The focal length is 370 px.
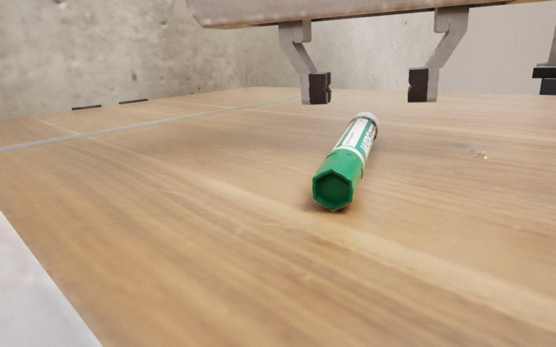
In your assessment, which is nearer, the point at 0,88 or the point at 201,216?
the point at 201,216

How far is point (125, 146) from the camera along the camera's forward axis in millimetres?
270

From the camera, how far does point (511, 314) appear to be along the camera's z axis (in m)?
0.08

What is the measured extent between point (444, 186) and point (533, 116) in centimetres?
18.9

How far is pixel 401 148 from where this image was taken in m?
0.22

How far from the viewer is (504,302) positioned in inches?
3.33

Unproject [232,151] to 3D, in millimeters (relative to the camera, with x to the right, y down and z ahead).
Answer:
(-29, -14, 236)

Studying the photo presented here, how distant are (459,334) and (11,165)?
263mm

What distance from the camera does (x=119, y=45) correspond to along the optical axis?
548mm

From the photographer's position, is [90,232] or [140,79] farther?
[140,79]

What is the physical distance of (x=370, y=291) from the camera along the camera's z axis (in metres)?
0.09

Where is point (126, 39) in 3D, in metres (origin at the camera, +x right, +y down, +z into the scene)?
(-0.229, -0.202, 0.554)

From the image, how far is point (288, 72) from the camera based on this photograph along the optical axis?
31.28 inches

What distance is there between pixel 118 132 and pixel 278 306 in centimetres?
28.8

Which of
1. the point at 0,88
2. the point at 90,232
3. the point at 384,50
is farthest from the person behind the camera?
the point at 384,50

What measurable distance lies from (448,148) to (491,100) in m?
0.21

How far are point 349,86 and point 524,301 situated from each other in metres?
0.92

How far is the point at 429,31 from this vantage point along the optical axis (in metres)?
1.19

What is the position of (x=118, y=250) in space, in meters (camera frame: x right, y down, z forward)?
(-0.052, 0.025, 0.119)

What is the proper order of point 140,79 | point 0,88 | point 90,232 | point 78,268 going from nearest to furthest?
1. point 78,268
2. point 90,232
3. point 0,88
4. point 140,79

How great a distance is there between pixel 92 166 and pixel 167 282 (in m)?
0.15

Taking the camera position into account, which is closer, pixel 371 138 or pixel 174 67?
pixel 371 138

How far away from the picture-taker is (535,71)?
1.917ft
